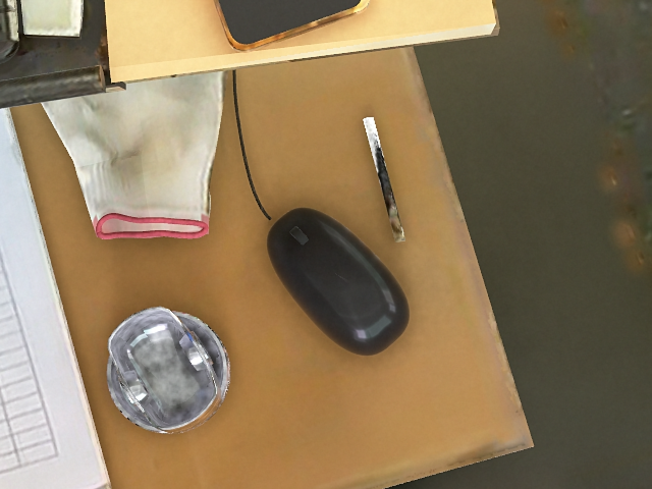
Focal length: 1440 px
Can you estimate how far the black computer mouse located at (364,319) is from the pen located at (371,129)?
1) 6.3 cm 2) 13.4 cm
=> 2) 13.4 cm
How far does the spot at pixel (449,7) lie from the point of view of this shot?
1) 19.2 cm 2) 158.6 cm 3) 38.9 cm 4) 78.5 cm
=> 4) 78.5 cm
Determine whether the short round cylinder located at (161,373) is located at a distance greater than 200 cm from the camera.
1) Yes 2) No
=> 2) No
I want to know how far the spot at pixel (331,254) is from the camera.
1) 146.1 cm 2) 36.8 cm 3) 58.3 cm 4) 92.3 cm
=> 4) 92.3 cm
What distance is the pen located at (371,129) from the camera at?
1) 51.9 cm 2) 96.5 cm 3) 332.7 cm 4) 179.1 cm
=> 2) 96.5 cm
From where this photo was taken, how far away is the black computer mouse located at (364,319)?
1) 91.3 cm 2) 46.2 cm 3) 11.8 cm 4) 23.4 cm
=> 1) 91.3 cm
